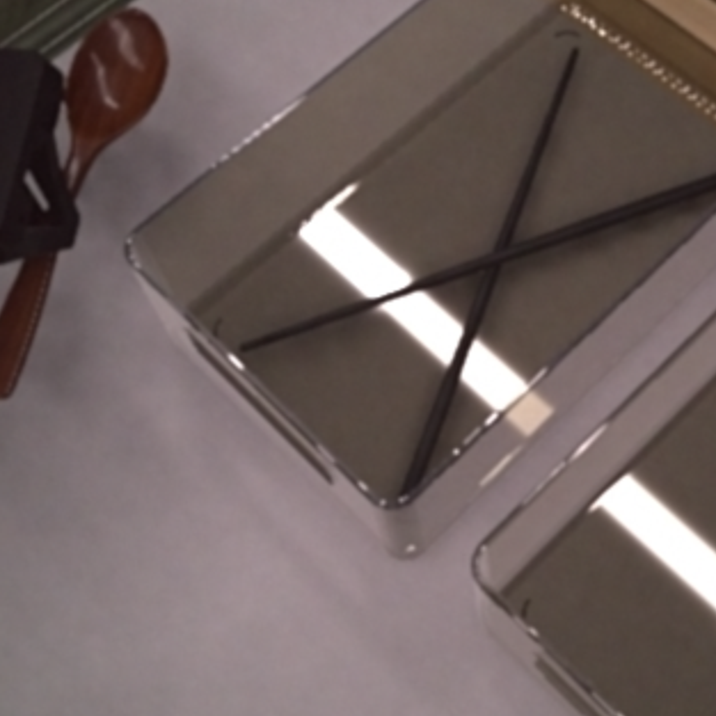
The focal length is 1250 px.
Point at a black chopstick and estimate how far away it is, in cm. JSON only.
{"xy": [618, 218], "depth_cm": 54.0}
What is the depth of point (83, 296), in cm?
55.0
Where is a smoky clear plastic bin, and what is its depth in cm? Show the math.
Pixel: (293, 202)
Edge pixels: (361, 46), (644, 338)
Size in pixels = sqrt((644 - 361)**2 + (338 - 46)**2) = 407 px
Real size ~ 16.4 cm
Distance from the camera = focal length * real size / size in pixels = 1250 * 16.4 / 407 = 50.4 cm
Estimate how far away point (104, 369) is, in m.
0.534
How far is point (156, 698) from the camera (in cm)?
47.3
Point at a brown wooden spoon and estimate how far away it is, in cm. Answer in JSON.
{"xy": [113, 92], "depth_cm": 54.4}
